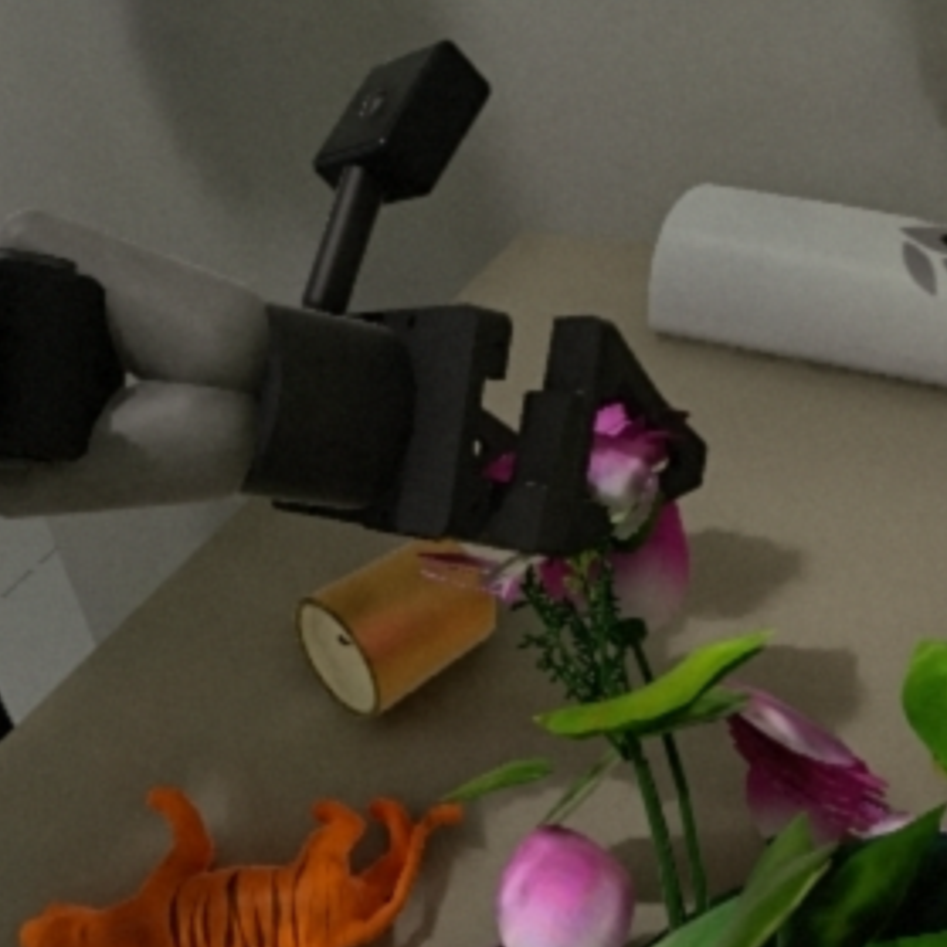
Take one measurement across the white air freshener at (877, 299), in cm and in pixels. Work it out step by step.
True span ≈ 7.4 cm
Endpoints: (864, 369), (893, 214)
Span in pixels = sqrt((893 - 864)^2 + (369 - 214)^2) = 158 px
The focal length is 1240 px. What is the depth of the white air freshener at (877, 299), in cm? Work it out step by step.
Distance = focal length * true span / span in pixels = 1240 * 7.4 / 158 = 58.1 cm
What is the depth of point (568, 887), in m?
0.327
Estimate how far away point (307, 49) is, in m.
0.783
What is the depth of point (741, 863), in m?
0.396
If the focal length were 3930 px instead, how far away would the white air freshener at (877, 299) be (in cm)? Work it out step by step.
Distance = focal length * true span / span in pixels = 3930 * 7.4 / 158 = 184.1 cm
